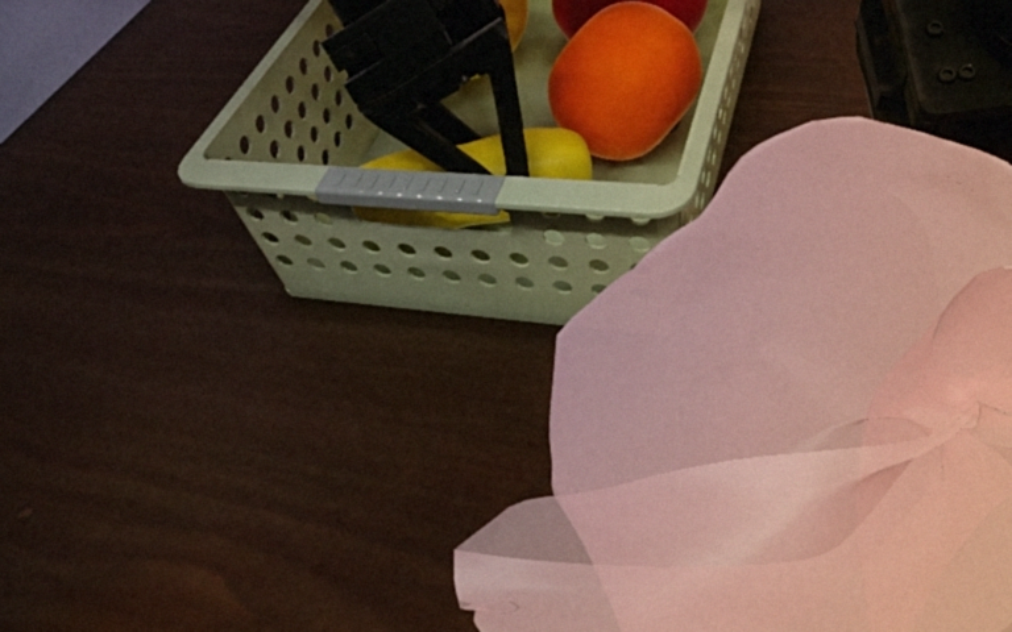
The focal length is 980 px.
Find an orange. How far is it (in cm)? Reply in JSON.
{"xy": [600, 100], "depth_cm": 43.4}
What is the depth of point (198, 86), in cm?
61.1
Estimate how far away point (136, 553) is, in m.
0.38
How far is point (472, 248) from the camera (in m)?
0.39
